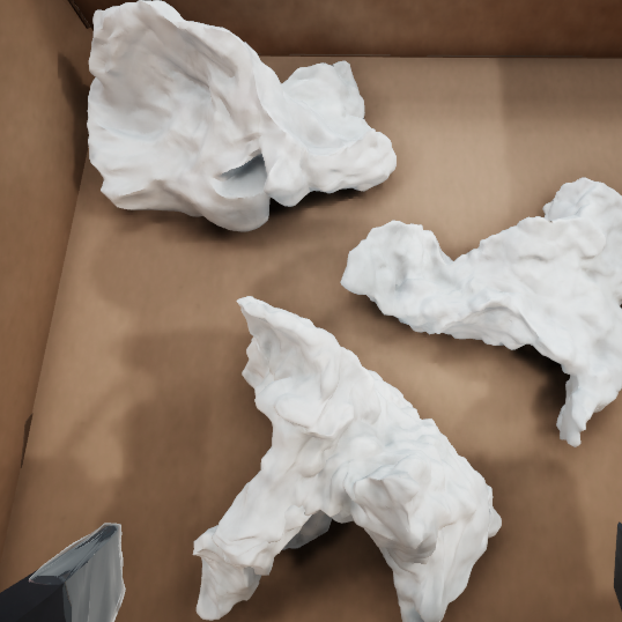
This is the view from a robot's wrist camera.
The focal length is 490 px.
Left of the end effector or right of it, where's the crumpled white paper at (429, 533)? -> I'd say right.
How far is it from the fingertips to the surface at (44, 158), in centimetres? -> About 12.8 centimetres from the surface at (44, 158).
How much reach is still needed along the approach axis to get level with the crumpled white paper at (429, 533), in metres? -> Around 0.015 metres forward.
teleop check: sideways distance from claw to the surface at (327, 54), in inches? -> 0.6 inches to the left.
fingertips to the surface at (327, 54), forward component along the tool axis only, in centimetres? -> 10.4 centimetres in the pointing direction.
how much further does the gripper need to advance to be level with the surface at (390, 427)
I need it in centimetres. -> Roughly 3.7 centimetres.
